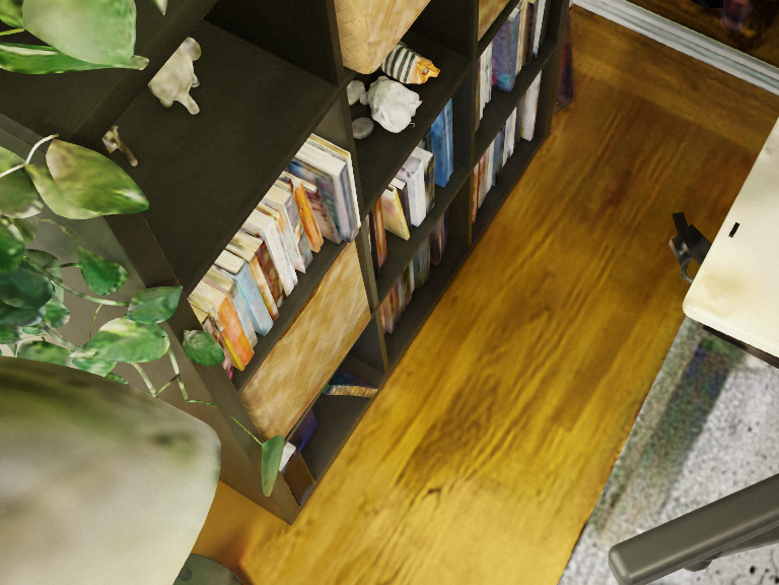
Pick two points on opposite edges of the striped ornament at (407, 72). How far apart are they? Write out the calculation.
Actual span ≈ 5.5 cm
Edge pixels: (401, 82), (418, 54)
Apparent span = √((418 − 401)² + (82 − 54)²) = 33 px
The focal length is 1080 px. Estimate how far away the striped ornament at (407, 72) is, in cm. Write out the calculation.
Distance = focal length × actual span / apparent span = 1080 × 5.5 / 33 = 180.0 cm
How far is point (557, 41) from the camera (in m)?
2.243
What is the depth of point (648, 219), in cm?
250.7
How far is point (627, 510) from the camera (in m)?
2.219
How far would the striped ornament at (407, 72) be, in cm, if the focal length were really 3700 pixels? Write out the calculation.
Distance = focal length × actual span / apparent span = 3700 × 5.5 / 33 = 616.7 cm
